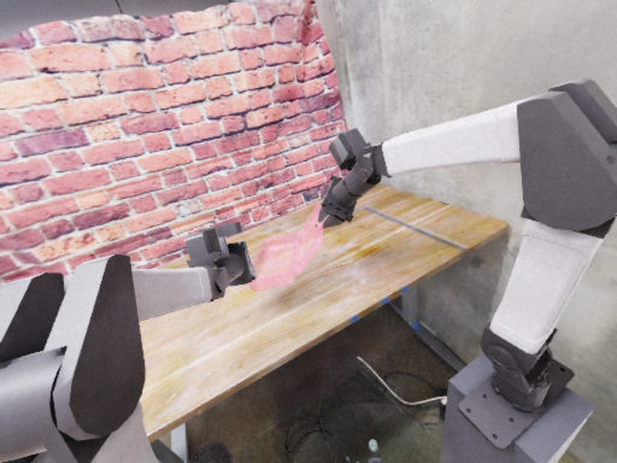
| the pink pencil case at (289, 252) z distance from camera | 75.3 centimeters |
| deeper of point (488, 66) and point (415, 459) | point (415, 459) |
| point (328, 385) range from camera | 132.7 centimeters |
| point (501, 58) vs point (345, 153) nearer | point (345, 153) |
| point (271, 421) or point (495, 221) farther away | point (271, 421) |
